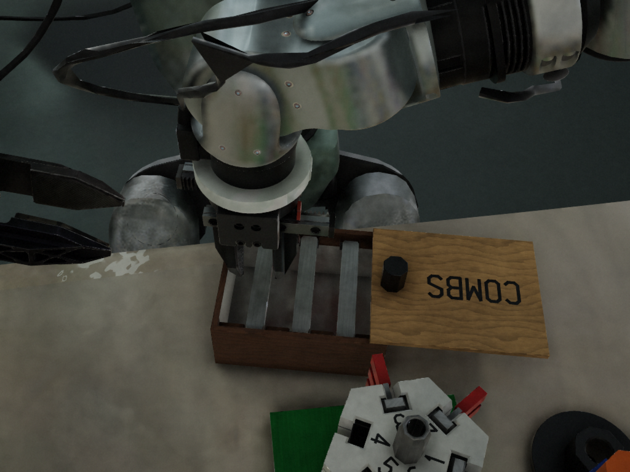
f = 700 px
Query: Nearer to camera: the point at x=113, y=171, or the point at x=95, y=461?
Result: the point at x=95, y=461
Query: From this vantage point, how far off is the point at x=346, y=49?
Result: around 30.0 centimetres
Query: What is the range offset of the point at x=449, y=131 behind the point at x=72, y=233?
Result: around 141.2 centimetres
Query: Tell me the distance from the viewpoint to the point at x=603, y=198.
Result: around 166.5 centimetres
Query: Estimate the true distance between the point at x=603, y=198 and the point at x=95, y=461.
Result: around 148.9 centimetres
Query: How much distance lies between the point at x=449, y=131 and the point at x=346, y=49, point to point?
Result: around 153.3 centimetres
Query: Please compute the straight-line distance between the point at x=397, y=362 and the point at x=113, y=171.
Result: around 129.4 centimetres
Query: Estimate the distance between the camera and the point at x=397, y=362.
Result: around 50.0 centimetres
